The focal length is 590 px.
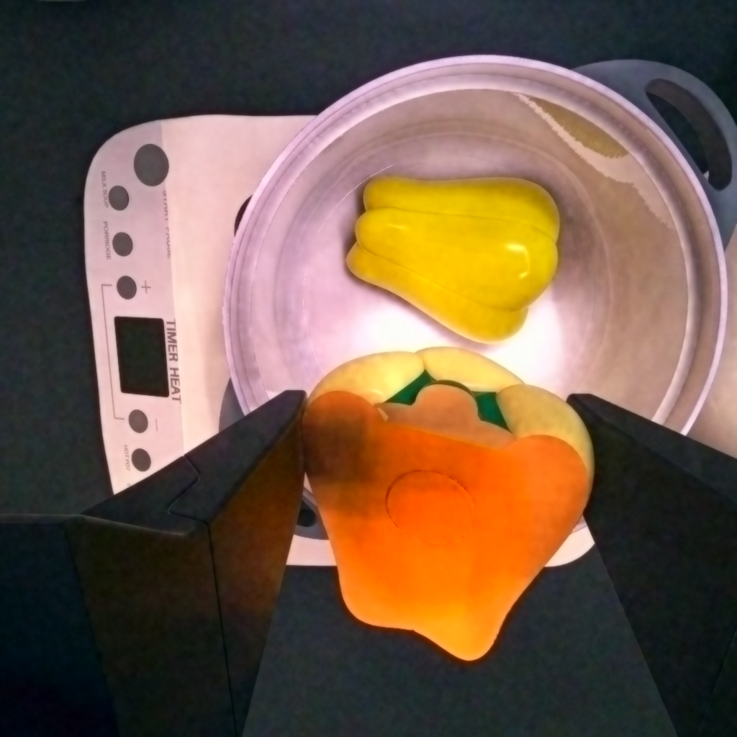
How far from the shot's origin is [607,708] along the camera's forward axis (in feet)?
0.872

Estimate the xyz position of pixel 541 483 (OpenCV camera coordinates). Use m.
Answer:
(0.028, 0.019, 0.095)

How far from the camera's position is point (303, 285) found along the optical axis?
188 millimetres

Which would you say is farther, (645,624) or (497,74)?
(497,74)

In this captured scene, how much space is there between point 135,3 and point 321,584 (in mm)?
235

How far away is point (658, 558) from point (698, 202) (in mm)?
86

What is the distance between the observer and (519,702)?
266 millimetres

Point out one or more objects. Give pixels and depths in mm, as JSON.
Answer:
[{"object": "yellow vegetable", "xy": [488, 240], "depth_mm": 160}]

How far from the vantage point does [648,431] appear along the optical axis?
0.089m

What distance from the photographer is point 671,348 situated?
14.8 cm

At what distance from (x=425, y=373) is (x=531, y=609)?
194 millimetres

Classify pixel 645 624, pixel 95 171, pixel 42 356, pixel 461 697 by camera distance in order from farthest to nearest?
pixel 461 697 → pixel 42 356 → pixel 95 171 → pixel 645 624

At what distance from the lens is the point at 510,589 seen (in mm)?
106

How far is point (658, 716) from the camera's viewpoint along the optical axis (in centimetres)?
26.6

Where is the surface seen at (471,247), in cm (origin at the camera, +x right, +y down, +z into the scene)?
(2.8, -3.3, 16.1)

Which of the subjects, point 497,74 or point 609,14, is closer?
point 497,74

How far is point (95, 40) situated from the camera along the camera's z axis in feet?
0.684

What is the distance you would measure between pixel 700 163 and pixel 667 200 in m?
0.101
